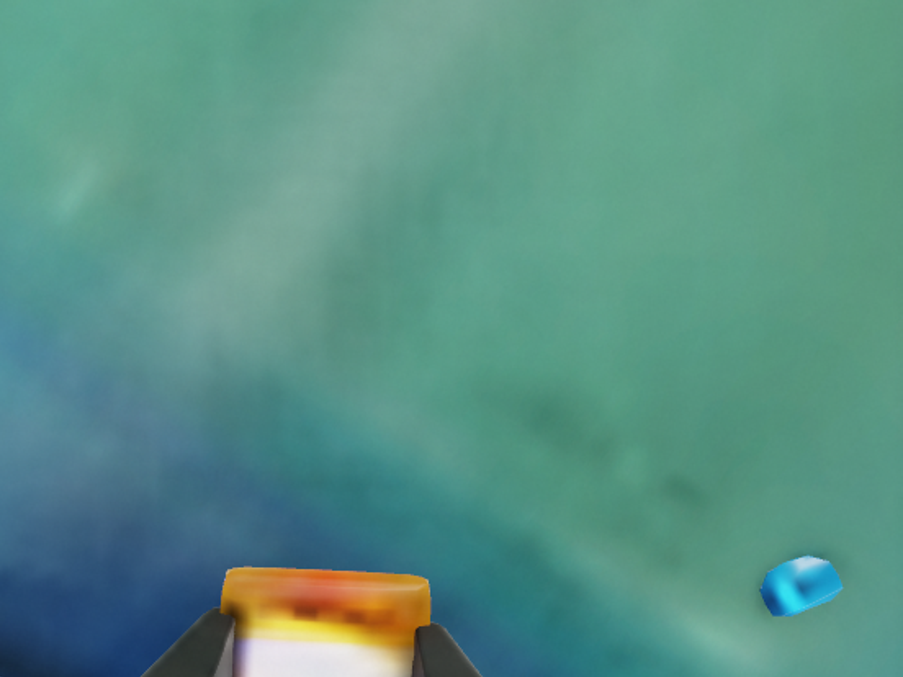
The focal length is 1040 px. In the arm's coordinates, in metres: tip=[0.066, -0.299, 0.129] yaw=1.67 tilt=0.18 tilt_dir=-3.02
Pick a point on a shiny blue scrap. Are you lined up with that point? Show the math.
Shiny blue scrap: pixel (794, 576)
Going straight down, the gripper lands at: (338, 461)
Offset right in the image ≈ 0.079 m
Offset up in the image ≈ -0.015 m
Image right, in the arm's axes = (cos(yaw), sin(yaw)) = (cos(1.67), sin(1.67)) = (-0.099, 0.995)
Image up, in the arm's axes = (-sin(yaw), cos(yaw)) = (-0.995, -0.099)
Move = offset right · image right + offset up · image up = 0.079 · (-0.099, 0.995) + (-0.015) · (-0.995, -0.099) = (0.007, 0.080) m
Target = tip + move = (0.066, -0.299) + (0.007, 0.080) = (0.073, -0.219) m
Distance to move = √(0.007² + 0.080²) = 0.080 m
Lined up (within 0.02 m)? 0.080 ≥ 0.02, so no
